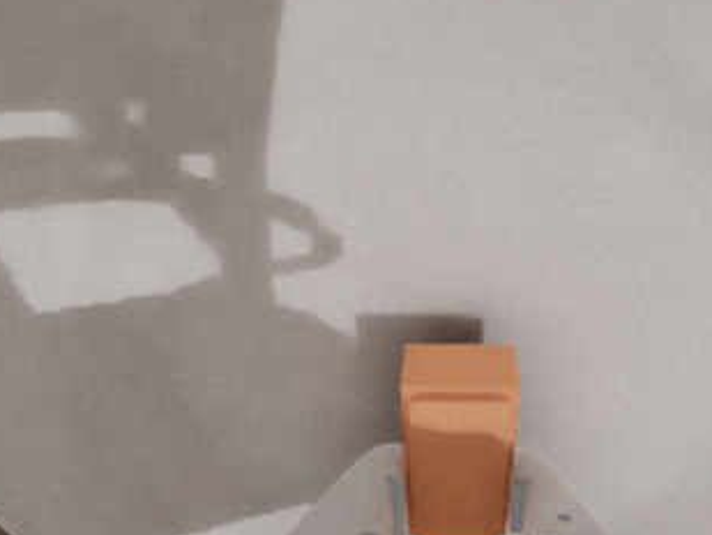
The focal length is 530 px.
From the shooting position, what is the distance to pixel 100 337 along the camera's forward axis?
0.296 ft

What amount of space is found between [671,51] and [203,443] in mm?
98

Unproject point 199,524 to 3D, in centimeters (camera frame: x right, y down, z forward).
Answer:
(-2.9, 5.3, 10.9)

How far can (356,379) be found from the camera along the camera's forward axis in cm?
9.2

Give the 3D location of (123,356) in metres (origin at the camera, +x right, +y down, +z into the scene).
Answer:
(-0.035, 0.016, 0.093)

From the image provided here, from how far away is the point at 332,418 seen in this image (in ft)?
0.319

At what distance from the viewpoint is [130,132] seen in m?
0.072

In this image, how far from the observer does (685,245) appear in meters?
0.069

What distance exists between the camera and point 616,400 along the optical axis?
8.4 centimetres

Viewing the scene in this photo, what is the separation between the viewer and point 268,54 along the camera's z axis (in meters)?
0.066

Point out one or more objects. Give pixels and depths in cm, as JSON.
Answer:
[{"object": "orange block", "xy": [480, 390], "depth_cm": 6.6}]

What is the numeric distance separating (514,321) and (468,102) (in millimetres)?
34

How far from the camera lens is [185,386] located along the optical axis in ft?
0.321
